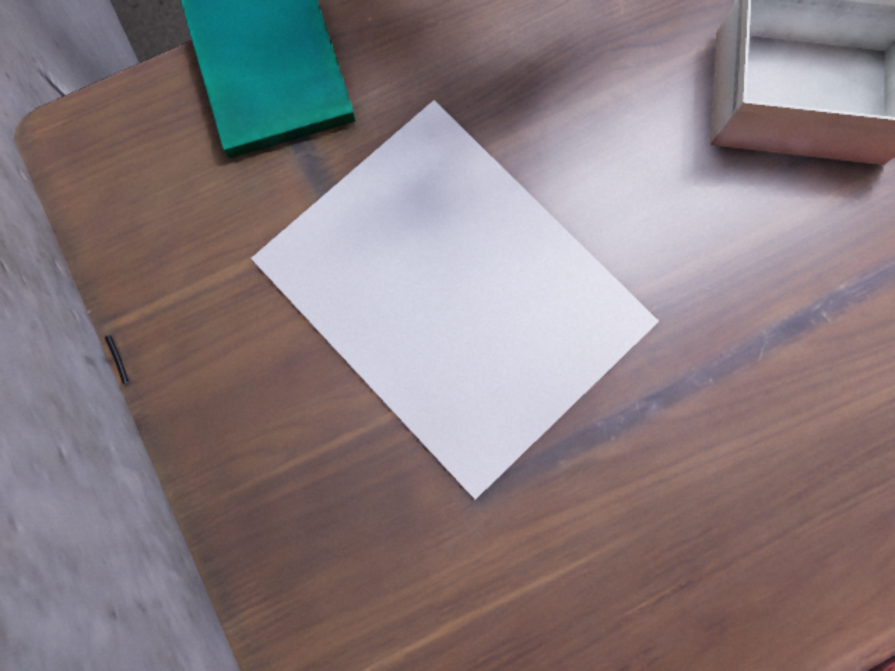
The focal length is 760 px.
1. Does a 360 mm opening suffice to grasp the white rectangular sheet near 441,297 across its width?
yes
